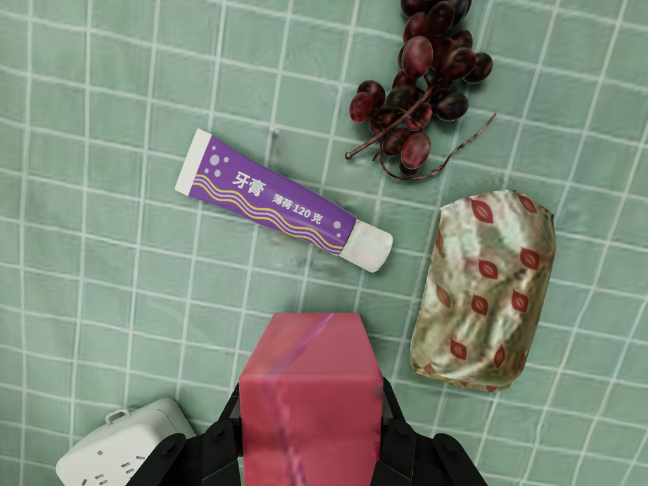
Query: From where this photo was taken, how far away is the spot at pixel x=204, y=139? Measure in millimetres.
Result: about 153 millimetres
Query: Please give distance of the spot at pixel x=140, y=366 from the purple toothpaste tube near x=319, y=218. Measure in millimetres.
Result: about 215 millimetres
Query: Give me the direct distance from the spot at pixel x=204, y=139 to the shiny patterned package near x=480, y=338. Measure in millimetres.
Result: about 253 millimetres
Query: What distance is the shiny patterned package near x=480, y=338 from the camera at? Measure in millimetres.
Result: about 144 millimetres
